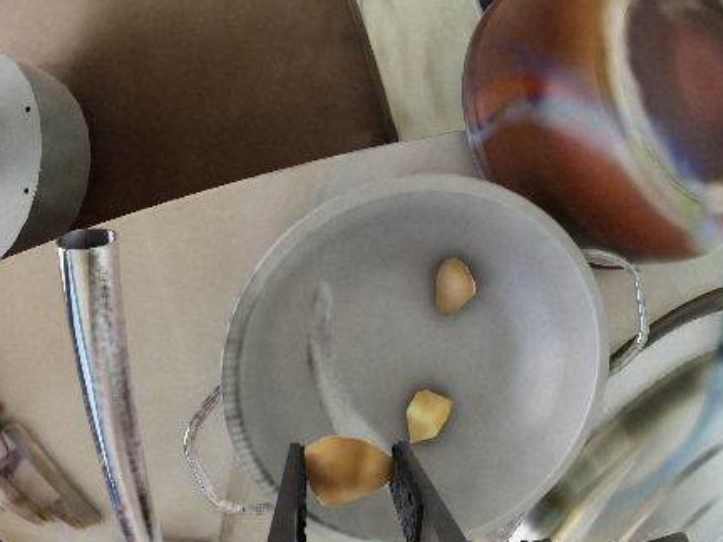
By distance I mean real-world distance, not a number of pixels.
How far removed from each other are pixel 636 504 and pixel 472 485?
148 mm

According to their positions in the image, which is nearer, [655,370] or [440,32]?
[655,370]

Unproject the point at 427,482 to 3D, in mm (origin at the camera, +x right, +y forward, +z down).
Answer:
(24, 153, 73)

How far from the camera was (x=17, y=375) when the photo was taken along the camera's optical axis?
0.937 feet

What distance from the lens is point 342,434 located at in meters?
0.31

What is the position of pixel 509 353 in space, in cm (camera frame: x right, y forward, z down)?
(10.2, 31.3, 5.5)

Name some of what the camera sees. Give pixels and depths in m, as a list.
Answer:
- steel saucepan [96,340]: 0.163 m

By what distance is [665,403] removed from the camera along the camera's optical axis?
1.050ft

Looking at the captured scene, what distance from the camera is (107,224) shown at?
0.922 feet

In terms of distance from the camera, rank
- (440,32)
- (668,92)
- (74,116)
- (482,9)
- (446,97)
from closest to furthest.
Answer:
(668,92), (482,9), (440,32), (446,97), (74,116)

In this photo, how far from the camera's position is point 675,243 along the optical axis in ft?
0.72

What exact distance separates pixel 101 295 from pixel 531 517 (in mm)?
342

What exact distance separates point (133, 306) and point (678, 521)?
460 mm

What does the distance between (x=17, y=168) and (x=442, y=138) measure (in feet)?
2.72

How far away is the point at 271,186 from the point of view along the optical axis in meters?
0.29

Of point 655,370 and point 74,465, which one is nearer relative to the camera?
point 74,465

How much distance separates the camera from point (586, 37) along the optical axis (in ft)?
0.63

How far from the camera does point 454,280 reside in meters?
0.29
